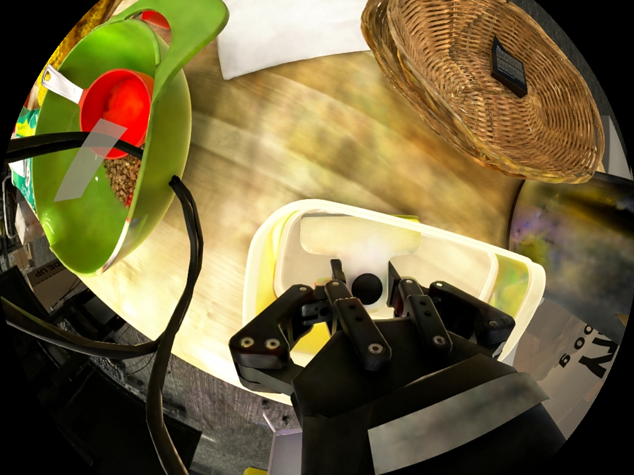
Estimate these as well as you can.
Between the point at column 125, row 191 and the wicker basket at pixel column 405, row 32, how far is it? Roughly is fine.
Approximately 10in.

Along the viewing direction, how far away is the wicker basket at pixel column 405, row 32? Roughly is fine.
Approximately 3in.

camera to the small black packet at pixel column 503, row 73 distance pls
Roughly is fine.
Approximately 4in.

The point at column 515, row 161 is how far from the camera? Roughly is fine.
Approximately 4in.

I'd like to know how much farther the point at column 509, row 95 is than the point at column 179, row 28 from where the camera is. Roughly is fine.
Approximately 2in.

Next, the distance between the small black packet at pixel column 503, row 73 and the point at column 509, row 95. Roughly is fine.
Approximately 1in.

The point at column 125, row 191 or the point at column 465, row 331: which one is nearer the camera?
The point at column 465, row 331.

